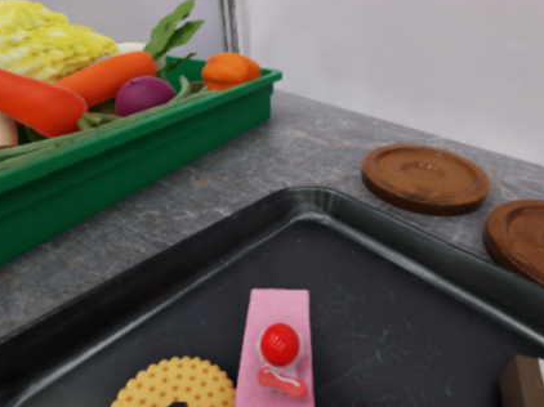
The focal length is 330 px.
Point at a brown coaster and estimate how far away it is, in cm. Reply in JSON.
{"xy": [460, 178], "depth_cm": 29.3}
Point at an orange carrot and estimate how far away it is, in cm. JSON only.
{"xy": [108, 72], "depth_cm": 32.7}
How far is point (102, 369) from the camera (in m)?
0.152
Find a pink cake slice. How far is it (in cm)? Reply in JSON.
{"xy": [282, 401], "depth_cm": 11.1}
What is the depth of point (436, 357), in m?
0.157
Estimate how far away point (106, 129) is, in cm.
26.2
